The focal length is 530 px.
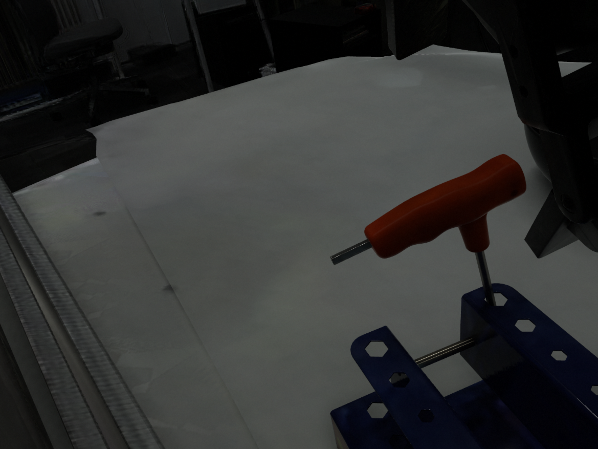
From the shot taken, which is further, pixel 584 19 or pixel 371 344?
pixel 371 344

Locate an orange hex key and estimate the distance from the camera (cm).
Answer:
(424, 213), 22.9 cm

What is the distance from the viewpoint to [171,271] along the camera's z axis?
46.4cm

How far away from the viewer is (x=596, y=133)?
124mm

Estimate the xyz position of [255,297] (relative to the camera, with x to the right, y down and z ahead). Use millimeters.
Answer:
(-35, 58, 420)

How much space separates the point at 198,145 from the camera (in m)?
0.673

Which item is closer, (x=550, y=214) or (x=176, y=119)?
(x=550, y=214)

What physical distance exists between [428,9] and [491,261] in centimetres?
27.0

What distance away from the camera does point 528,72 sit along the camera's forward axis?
0.357 feet

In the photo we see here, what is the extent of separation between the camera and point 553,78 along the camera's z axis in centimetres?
10.8

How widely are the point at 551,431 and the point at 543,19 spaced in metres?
0.204

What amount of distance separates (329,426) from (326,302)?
0.107 metres

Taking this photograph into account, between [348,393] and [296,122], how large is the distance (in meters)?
0.428

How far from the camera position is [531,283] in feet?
1.277

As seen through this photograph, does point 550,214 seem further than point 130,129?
No

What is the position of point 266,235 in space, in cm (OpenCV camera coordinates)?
(-3.0, 1.0, 48.9)

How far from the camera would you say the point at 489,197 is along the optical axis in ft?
0.758

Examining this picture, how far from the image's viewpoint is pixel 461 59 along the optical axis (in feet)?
2.574
